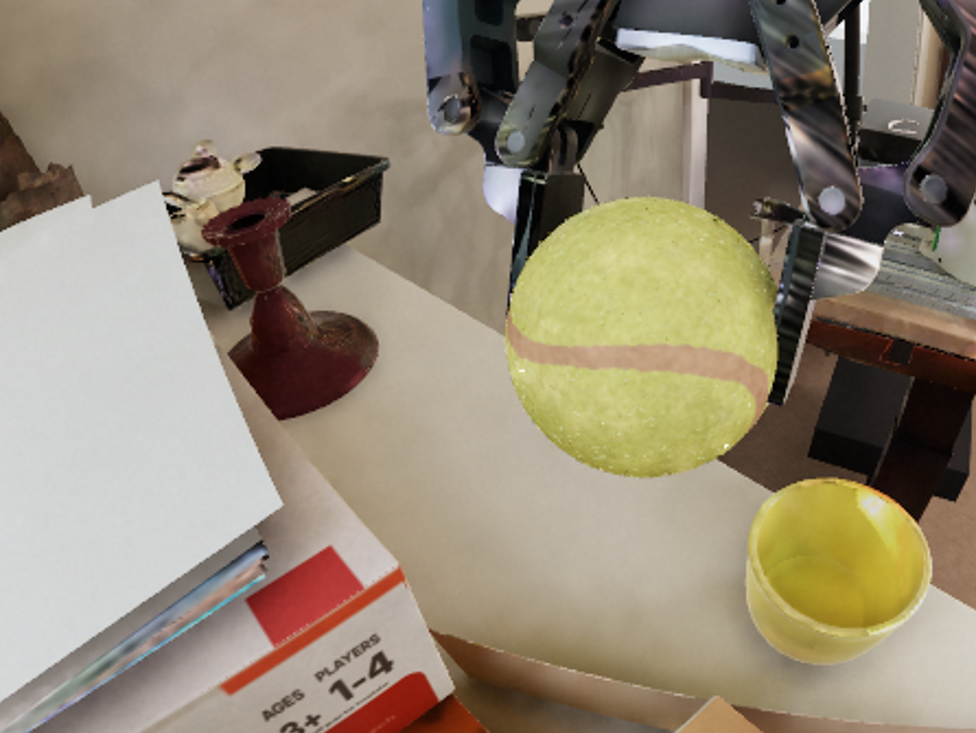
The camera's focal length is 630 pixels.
Check whether the yellow green tennis ball near (646, 278) measures more than 3 cm from side to side. Write 1 for yes and 0 for no.
1

Give the depth of the dark candlestick holder near (281, 357) relative to the camera. Use cm.
30

distance camera the yellow green tennis ball near (646, 278)
Use cm.
11

